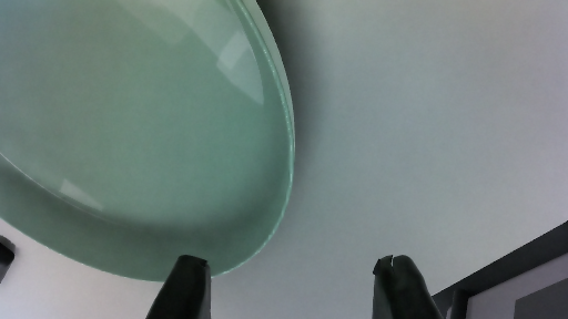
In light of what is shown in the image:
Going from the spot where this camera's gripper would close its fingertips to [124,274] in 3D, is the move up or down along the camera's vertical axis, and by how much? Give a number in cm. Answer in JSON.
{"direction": "down", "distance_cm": 2.6}

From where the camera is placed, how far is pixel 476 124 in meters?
0.178

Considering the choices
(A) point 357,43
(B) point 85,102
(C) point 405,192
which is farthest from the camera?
(B) point 85,102

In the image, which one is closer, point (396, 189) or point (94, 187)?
point (396, 189)

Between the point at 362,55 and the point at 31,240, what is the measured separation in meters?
0.226

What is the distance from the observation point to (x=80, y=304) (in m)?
0.344

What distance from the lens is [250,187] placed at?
22.6cm

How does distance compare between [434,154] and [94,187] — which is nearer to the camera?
[434,154]

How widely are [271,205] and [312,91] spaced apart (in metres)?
0.048

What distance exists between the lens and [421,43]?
0.168 m

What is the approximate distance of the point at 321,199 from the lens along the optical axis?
8.69 inches

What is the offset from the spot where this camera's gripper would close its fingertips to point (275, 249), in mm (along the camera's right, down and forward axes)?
(-6, 13, 127)

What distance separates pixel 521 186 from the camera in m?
0.185

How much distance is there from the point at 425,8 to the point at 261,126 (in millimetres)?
70

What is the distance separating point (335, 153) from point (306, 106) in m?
0.020

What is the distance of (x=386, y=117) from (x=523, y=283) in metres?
0.844

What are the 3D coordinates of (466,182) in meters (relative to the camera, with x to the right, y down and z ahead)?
(0.059, 0.007, 0.192)

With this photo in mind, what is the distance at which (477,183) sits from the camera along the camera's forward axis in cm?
19.0

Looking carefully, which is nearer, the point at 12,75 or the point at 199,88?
the point at 199,88

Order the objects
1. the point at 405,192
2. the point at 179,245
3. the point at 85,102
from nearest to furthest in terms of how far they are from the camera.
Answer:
the point at 405,192 < the point at 85,102 < the point at 179,245

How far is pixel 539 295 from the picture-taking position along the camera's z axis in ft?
0.793

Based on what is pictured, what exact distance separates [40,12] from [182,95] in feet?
0.190

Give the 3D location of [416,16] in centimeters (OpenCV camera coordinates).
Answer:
(3.6, -3.9, 16.4)

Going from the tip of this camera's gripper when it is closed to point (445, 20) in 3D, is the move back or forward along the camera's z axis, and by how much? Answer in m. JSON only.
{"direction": "forward", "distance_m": 0.040}

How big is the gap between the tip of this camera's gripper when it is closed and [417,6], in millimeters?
85

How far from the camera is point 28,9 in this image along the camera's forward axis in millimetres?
211

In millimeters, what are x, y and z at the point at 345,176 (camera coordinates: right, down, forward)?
(22, 6, 209)
